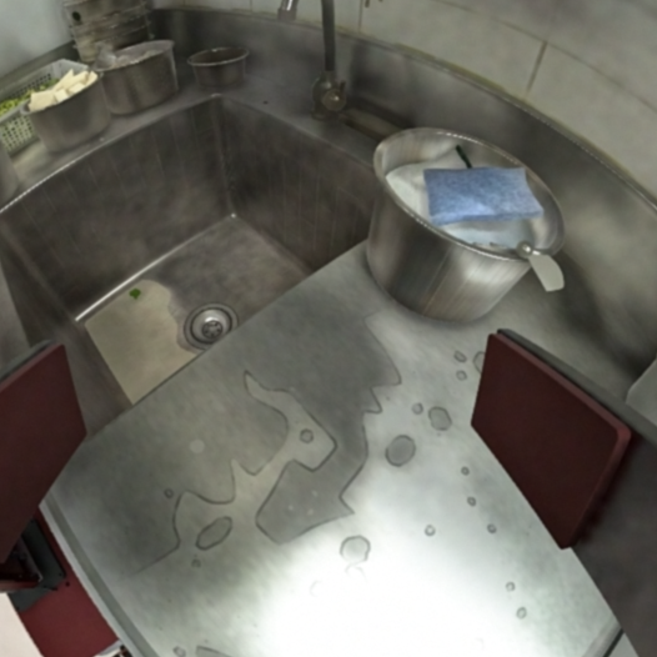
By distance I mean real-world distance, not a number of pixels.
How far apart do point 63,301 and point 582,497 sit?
2.998 ft

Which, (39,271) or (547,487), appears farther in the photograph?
(39,271)

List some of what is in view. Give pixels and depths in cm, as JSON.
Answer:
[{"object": "blue sponge", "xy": [454, 205], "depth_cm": 31.8}, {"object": "small empty steel pot", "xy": [217, 75], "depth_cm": 65.3}]

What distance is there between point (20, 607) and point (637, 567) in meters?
1.051

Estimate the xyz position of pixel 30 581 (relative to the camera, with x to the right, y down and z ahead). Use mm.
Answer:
(-614, 501, 484)

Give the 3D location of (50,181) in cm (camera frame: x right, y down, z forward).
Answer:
(-48.6, -28.7, 52.8)

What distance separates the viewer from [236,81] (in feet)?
2.261

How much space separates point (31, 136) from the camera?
23.42 inches

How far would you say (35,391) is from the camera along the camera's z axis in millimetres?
56

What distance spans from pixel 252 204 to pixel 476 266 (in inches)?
26.96

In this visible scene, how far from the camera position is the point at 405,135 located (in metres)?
0.365

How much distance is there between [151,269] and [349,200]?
0.517 meters

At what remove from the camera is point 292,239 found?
83.0 cm

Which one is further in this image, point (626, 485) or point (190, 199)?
point (190, 199)

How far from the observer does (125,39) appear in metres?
0.603

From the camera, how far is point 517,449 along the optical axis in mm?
65

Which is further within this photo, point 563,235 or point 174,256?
point 174,256

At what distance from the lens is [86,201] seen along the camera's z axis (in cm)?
61.7
